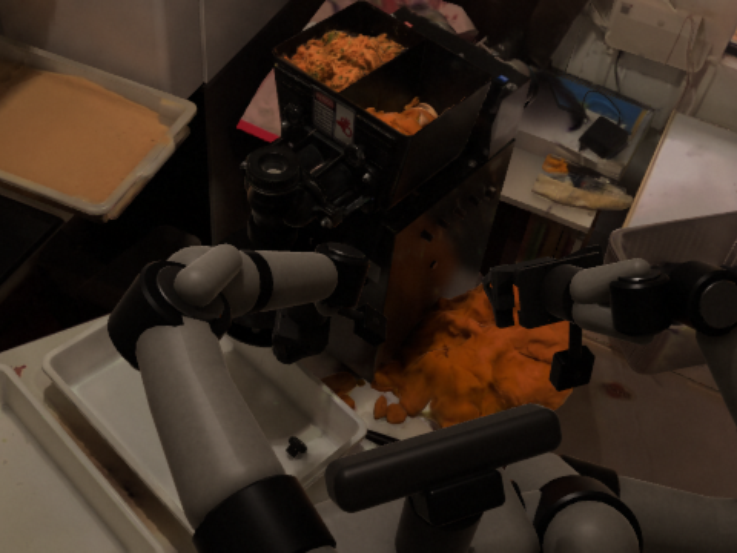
> Which one is more distant from the lens: the spot at pixel <54, 260> or the spot at pixel <186, 60>? Answer in a sentence.
The farther one is the spot at pixel <54, 260>.
> Which one is more distant from the lens: the spot at pixel <85, 504> or the white rectangular tray seen at <143, 102>? Answer in a sentence.
The farther one is the white rectangular tray seen at <143, 102>.
> Which one is more distant from the lens: the spot at pixel <361, 374> or the spot at pixel <464, 550>? Answer in a sentence.
The farther one is the spot at pixel <361, 374>.
> Which one is more distant from the lens: the spot at pixel <338, 129> or the spot at pixel <146, 52>? Answer in a sentence.
The farther one is the spot at pixel <146, 52>.
